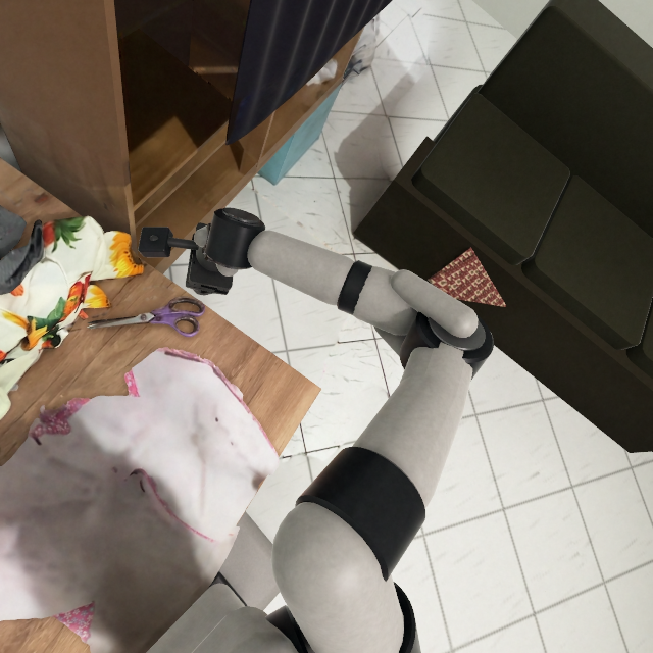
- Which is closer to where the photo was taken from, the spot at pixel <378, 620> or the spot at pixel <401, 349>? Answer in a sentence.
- Comparing how far the spot at pixel <378, 620> and the spot at pixel <401, 349> are from the camera, the nearer is the spot at pixel <378, 620>.
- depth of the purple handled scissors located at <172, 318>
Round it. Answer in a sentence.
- The scene depth at the purple handled scissors located at <172, 318> is 0.90 meters.
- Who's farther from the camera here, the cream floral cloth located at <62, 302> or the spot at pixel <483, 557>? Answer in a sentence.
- Comparing the cream floral cloth located at <62, 302> with the spot at pixel <483, 557>, the object at greater depth is the spot at pixel <483, 557>.
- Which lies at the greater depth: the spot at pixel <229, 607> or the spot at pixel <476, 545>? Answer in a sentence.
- For the spot at pixel <229, 607> versus the spot at pixel <476, 545>, the deeper object is the spot at pixel <476, 545>.
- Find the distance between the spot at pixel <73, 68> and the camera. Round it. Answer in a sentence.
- From the viewpoint of this photo, the spot at pixel <73, 68> is 0.64 meters away.
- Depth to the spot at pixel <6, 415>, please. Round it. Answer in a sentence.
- The camera is separated from the spot at pixel <6, 415> by 0.76 meters.
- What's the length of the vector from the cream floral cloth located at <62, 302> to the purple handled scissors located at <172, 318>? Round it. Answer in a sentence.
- The real-world distance between the cream floral cloth located at <62, 302> and the purple handled scissors located at <172, 318> is approximately 0.19 meters.
